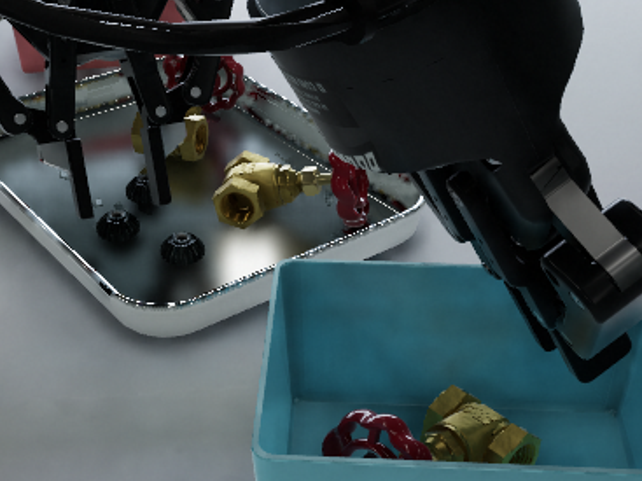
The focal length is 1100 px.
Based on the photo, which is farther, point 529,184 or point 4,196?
point 4,196

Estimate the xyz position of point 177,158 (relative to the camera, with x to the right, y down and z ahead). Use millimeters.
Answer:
(-79, -46, 608)

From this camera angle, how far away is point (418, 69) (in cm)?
25.0

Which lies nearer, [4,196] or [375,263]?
[375,263]

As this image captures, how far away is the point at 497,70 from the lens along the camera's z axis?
25.6cm

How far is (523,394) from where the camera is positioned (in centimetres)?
43.5

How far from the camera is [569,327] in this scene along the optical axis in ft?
1.007

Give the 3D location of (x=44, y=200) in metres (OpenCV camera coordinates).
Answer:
(-0.143, -0.021, 0.568)

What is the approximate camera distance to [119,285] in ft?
1.652

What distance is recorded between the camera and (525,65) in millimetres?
259

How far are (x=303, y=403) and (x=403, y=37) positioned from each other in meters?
0.224

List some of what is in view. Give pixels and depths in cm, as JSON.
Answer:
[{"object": "brass valve", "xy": [247, 182], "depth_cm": 53.8}, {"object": "black gear", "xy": [118, 228], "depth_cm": 53.1}]

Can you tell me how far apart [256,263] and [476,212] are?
0.232 meters

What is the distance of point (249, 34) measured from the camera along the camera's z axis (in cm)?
18.7

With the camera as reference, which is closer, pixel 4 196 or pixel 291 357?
pixel 291 357

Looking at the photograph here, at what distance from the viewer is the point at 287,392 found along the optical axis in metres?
0.420

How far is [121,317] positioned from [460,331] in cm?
14.9
